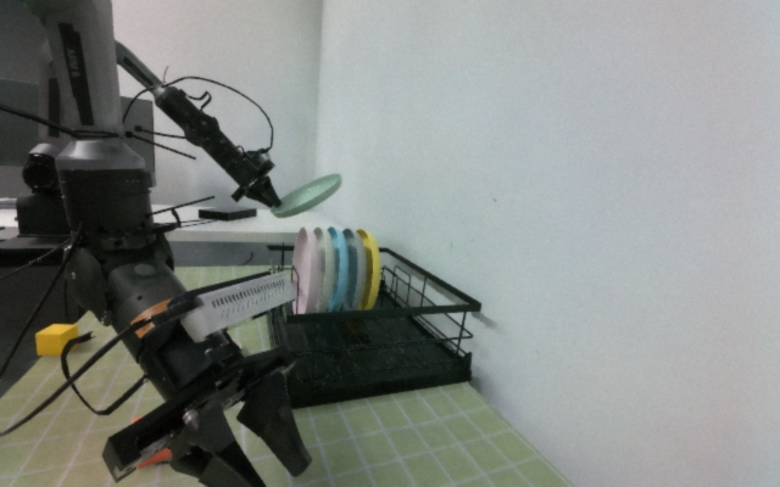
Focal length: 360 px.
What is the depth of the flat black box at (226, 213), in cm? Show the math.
Physical size ≈ 21.8 cm
Edge pixels: (198, 213), (257, 213)
Size in the image = 257 − 198 = 59 px
Depth = focal length × physical size ÷ size in the image = 360 × 21.8 ÷ 59 = 133.0 cm
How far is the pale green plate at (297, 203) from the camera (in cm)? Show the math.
Physical size ≈ 18.5 cm
Edge pixels: (273, 215), (341, 177)
Size in the image = √((341 − 273)² + (215 − 177)²) = 78 px
Depth = focal length × physical size ÷ size in the image = 360 × 18.5 ÷ 78 = 85.4 cm
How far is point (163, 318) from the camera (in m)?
0.21
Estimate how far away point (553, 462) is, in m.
0.47
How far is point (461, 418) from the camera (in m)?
0.48
